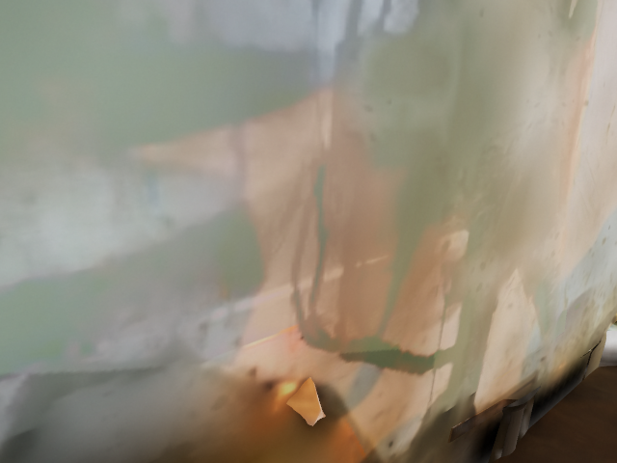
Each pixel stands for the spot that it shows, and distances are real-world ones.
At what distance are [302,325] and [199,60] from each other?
27.1 cm

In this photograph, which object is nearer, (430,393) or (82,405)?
(82,405)

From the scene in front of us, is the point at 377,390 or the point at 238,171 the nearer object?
the point at 238,171

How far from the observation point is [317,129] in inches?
15.63

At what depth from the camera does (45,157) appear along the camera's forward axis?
0.273 m

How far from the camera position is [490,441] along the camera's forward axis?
0.897 m

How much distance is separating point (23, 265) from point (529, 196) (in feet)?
2.235

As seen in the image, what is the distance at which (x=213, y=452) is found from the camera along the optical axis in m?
0.433

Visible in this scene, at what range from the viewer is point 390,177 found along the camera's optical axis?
477 millimetres

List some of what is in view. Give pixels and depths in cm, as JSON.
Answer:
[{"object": "orange cloth", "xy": [307, 401], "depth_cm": 48.2}]

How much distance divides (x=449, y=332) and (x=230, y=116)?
478 mm

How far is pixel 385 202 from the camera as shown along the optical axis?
48.2 cm

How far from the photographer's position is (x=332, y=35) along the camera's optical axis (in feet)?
1.245

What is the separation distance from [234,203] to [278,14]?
150 millimetres

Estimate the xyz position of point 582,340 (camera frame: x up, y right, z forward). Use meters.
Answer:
(-0.270, 0.677, 1.092)

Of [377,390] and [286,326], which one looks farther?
[377,390]

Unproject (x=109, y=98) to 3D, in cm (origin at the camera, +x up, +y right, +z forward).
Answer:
(8.5, -12.8, 28.5)

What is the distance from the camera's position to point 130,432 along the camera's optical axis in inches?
14.50
